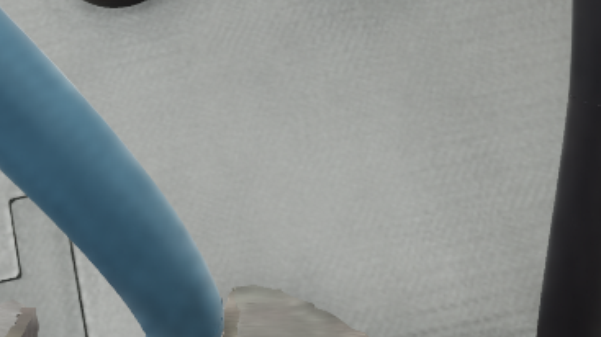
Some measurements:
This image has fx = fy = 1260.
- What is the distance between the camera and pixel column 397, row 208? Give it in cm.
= 12.2
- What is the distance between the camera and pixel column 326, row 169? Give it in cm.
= 12.4
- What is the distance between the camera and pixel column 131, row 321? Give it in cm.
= 12.0
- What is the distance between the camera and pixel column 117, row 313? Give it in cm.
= 12.0
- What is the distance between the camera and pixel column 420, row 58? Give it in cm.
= 12.6
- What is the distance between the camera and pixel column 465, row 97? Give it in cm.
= 12.5
